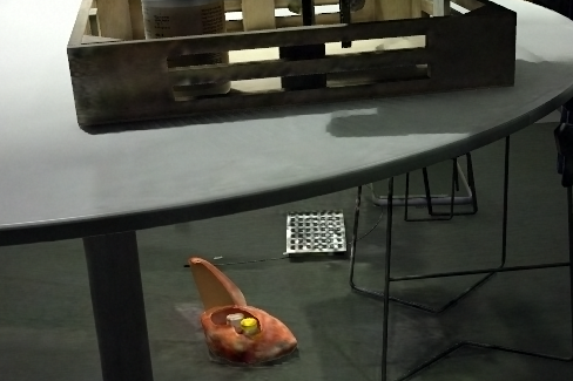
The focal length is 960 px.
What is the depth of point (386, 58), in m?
0.64
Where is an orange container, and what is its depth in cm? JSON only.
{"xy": [282, 342], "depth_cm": 236.3}
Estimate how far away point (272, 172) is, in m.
0.52
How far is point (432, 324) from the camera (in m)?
2.54
